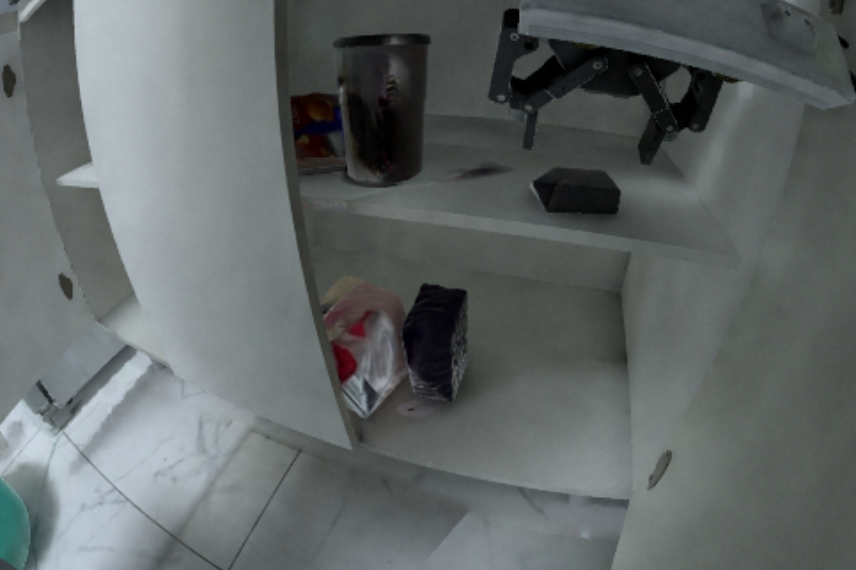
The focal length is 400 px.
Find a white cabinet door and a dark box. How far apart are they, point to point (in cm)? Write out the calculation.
White cabinet door: at (176, 138), depth ≈ 28.4 cm
Dark box: at (585, 200), depth ≈ 32.7 cm
Offset across the image ≈ 37.7 cm
Depth offset = 32.7 − 28.4 = 4.3 cm
Distance = √(offset across the image² + depth offset²) = √(37.7² + 4.3²) = 37.9 cm
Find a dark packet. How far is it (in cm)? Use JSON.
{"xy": [440, 349], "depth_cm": 48.1}
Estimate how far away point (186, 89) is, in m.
0.257
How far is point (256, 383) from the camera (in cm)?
44.3
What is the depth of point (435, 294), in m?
0.516
